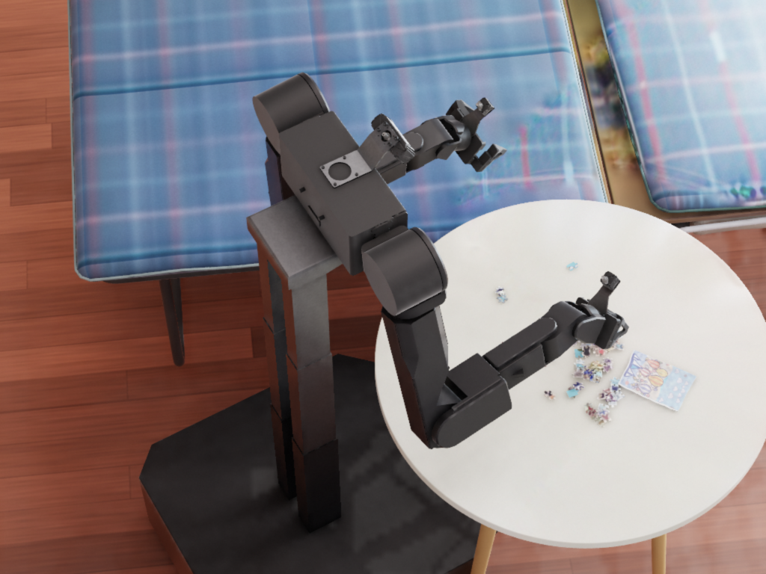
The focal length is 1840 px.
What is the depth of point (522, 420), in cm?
359.6
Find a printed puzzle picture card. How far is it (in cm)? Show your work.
Position in the image: (654, 380)
Edge pixels: (626, 367), (686, 394)
Apparent size = √((686 − 626)² + (394 − 367)²) = 66 px
Physical size ≈ 12.8 cm
Distance = focal length × physical size / apparent size = 1840 × 12.8 / 66 = 356.8 cm
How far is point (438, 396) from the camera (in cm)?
330.2
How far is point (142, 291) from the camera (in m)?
4.686
